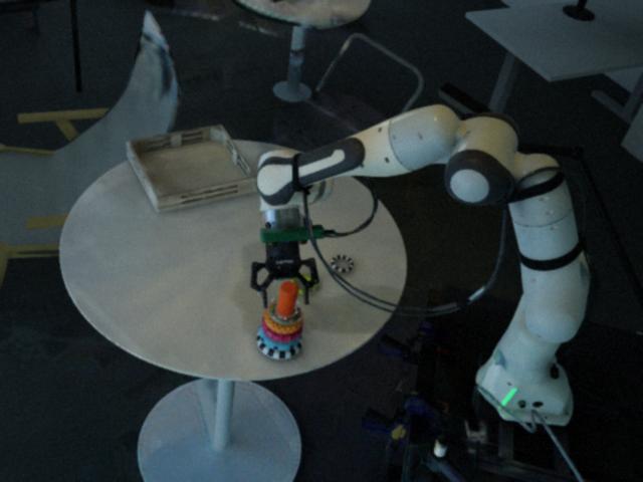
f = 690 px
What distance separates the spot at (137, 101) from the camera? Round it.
~2.9 m

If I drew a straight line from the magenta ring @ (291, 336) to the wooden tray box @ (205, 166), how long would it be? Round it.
~0.7 m

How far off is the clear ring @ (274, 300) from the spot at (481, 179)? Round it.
~0.6 m

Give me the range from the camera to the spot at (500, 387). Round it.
~1.5 m

